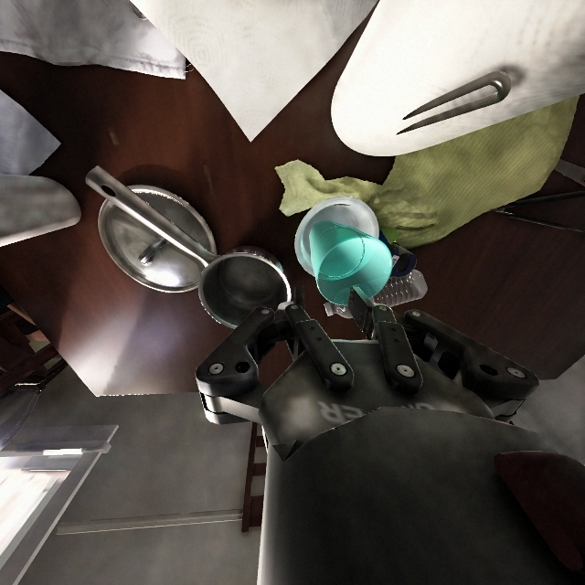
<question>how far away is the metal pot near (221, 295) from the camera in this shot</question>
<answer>Approximately 38.1 cm</answer>
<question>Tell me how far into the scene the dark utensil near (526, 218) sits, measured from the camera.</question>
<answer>Approximately 34.5 cm</answer>
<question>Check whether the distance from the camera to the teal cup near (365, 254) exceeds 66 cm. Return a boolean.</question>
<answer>False</answer>
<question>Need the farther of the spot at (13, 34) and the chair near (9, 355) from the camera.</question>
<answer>The chair near (9, 355)</answer>
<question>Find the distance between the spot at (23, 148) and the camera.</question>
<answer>Approximately 26.5 cm</answer>
